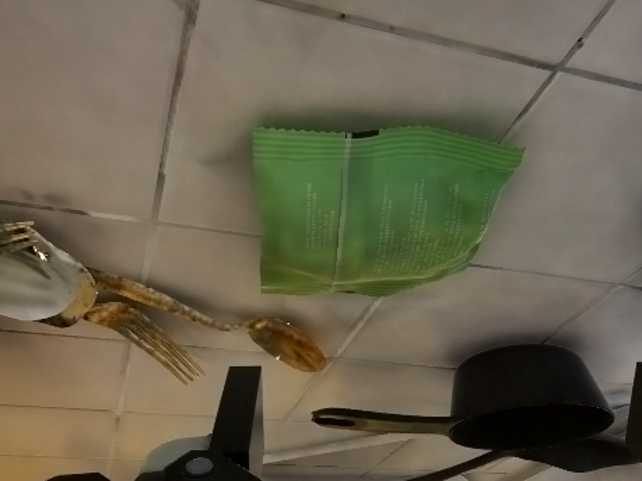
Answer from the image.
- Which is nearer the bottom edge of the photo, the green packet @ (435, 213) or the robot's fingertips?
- the robot's fingertips
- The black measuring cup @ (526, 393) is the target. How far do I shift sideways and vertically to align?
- right: 8.4 centimeters / down: 9.2 centimeters
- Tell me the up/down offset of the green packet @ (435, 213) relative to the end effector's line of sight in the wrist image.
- up: 2.3 centimeters
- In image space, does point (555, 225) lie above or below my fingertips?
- above
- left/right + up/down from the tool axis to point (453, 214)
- right: 2.1 centimeters / up: 2.3 centimeters
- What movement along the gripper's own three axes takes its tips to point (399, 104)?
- left: 0.2 centimeters / up: 6.2 centimeters / forward: 7.2 centimeters
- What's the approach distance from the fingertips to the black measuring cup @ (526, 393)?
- 16.6 centimeters
